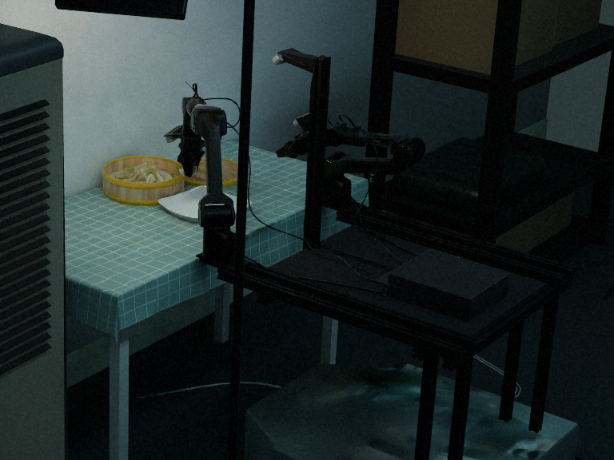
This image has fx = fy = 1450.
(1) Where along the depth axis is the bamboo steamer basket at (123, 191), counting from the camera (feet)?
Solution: 14.7 ft
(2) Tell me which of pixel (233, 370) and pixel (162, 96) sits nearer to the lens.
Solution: Pixel (233, 370)
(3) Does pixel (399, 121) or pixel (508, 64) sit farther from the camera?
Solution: Pixel (399, 121)
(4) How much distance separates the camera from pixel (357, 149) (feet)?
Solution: 19.4 ft
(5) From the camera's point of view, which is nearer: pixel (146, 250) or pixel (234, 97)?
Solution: Pixel (146, 250)
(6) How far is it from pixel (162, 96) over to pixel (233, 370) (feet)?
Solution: 5.1 ft
